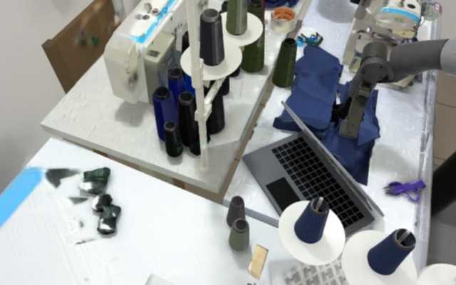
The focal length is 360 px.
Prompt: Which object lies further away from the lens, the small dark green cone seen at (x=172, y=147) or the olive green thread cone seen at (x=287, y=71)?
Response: The olive green thread cone.

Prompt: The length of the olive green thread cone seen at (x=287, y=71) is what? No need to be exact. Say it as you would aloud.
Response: Sixteen centimetres.

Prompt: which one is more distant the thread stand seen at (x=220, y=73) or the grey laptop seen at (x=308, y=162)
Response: The grey laptop.

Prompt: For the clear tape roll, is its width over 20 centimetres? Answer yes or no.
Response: No.

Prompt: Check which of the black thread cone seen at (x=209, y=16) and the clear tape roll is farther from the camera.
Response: The clear tape roll.

